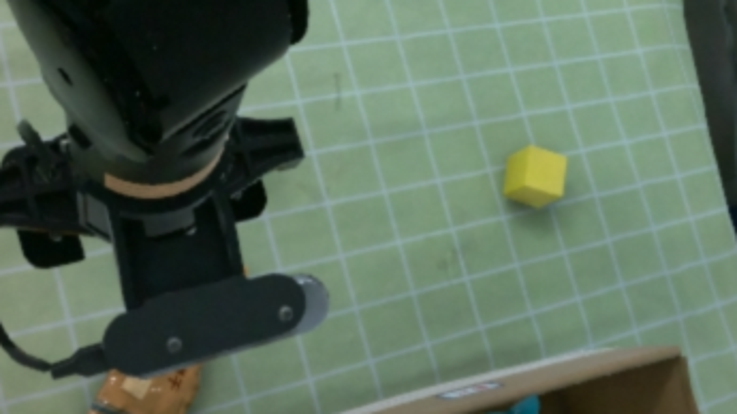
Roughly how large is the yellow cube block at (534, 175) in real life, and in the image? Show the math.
Real size ≈ 4.7 cm
Opposite edges: (531, 204), (538, 147)
Apparent size = √((538 - 531)² + (204 - 147)²) = 57 px
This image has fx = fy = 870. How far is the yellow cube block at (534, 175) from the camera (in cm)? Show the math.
Distance = focal length × real size / apparent size = 870 × 4.7 / 57 = 71.7 cm
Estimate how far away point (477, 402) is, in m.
0.48
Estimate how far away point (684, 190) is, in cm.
77.6
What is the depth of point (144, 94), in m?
0.22
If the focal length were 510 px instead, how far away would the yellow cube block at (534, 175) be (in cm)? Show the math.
Distance = focal length × real size / apparent size = 510 × 4.7 / 57 = 42.1 cm
